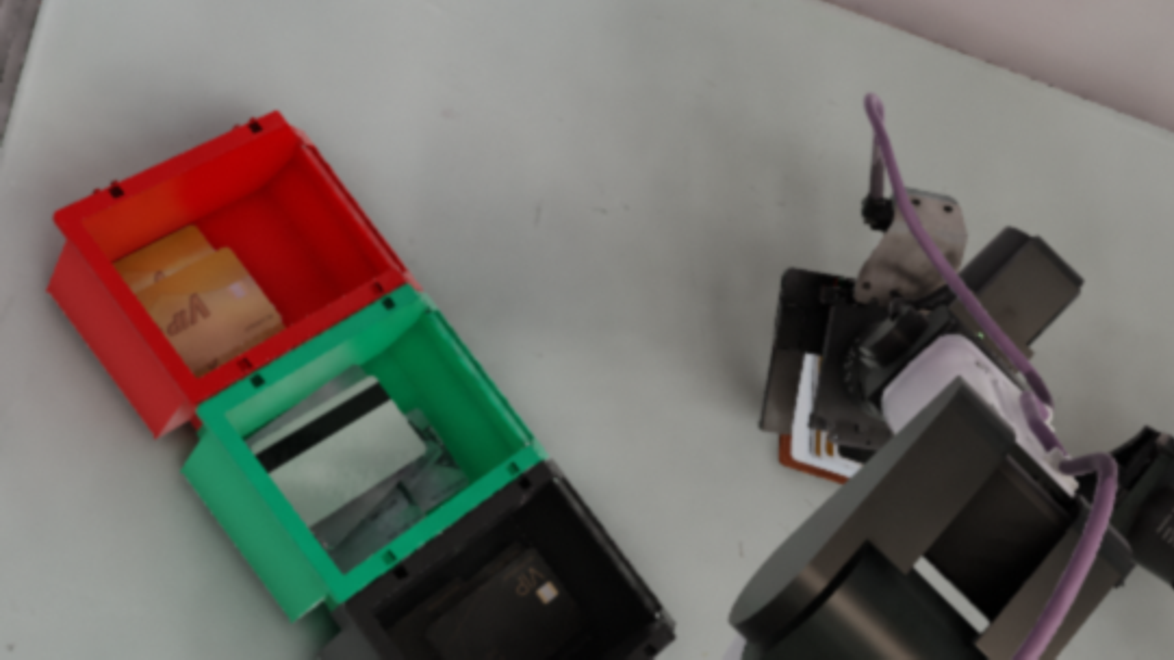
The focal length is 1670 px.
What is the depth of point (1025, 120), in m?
1.369
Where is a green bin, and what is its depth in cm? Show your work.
Pixel: (391, 354)
Edges: (228, 534), (476, 358)
Apparent size = √((476 - 228)² + (534 - 358)²) = 304 px
Physical size ≈ 17.2 cm
Depth = focal length · physical size / apparent size = 1670 · 17.2 / 304 = 94.5 cm
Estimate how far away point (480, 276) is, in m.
1.036
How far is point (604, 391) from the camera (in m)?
1.043
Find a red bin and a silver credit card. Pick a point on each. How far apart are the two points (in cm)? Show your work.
Red bin: at (307, 252), depth ≈ 98.0 cm
Silver credit card: at (304, 457), depth ≈ 90.3 cm
Gap in the image plane ≈ 11.3 cm
Depth gap = 98.0 - 90.3 = 7.7 cm
Straight-line distance = √(gap in the image plane² + depth gap²) = √(11.3² + 7.7²) = 13.7 cm
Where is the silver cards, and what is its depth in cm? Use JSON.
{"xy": [430, 480], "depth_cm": 94.8}
